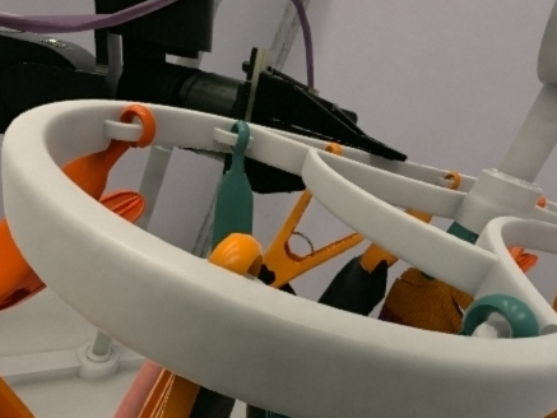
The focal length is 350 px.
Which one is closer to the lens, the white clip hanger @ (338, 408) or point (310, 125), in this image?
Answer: The white clip hanger @ (338, 408).
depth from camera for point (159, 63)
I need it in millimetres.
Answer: 264 millimetres.
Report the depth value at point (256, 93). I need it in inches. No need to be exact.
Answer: 8 inches.
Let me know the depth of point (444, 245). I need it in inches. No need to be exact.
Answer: 3 inches.
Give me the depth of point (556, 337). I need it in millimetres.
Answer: 43 millimetres.
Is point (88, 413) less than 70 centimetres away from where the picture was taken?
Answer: Yes.
